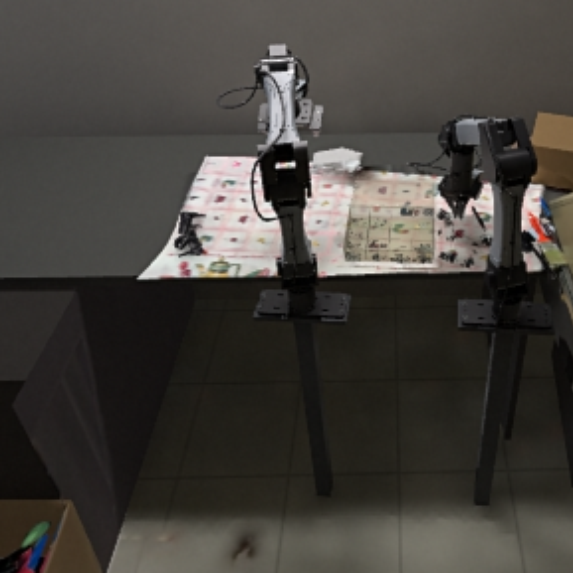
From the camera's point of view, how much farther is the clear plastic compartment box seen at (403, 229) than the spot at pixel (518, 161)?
0.44 meters
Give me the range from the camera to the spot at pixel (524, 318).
1.40 meters
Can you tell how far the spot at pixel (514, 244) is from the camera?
1.28 meters
